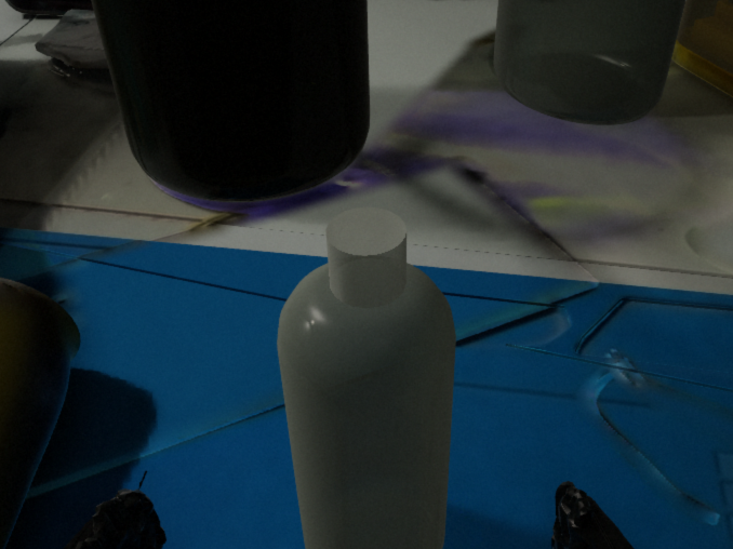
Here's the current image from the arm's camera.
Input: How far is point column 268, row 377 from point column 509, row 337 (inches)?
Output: Around 2.4 inches.
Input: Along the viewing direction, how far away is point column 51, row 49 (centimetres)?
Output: Around 31.9 centimetres.
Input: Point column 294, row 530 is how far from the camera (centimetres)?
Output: Around 15.8 centimetres.
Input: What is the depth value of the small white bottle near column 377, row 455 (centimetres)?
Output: Around 11.6 centimetres.
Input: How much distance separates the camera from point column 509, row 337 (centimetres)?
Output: Around 19.7 centimetres.
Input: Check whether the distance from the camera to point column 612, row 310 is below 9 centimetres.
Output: No.
